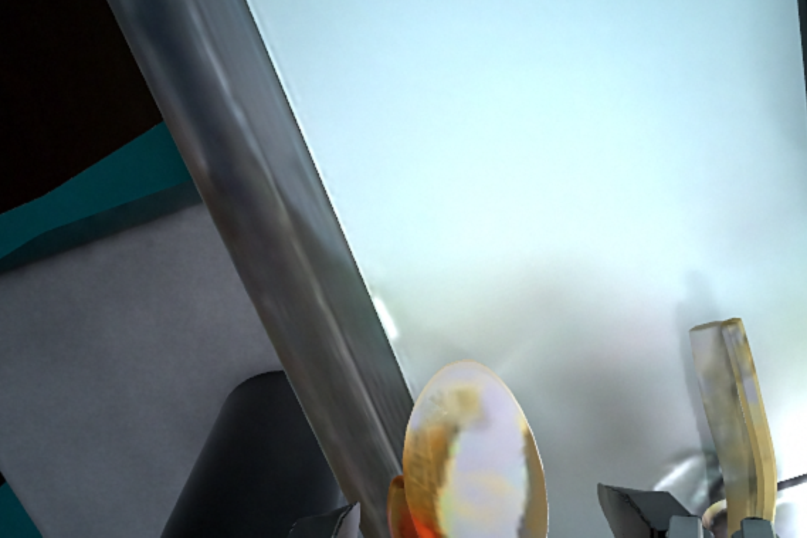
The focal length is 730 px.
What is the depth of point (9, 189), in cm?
41.9
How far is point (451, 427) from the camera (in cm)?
22.3
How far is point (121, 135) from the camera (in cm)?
56.6
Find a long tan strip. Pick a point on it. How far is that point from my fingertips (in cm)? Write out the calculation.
Where the fingertips would meet: pixel (479, 499), depth: about 22.2 cm
Long tan strip: pixel (748, 443), depth: about 24.7 cm
Ahead = object depth - fingertip depth = 24.7 - 22.2 = 2.5 cm
Right of the fingertips: about 9.2 cm
Down from the fingertips: about -1.0 cm
Distance = sqrt(ahead^2 + right^2 + down^2) = sqrt(2.5^2 + 9.2^2 + (-1.0)^2) = 9.6 cm
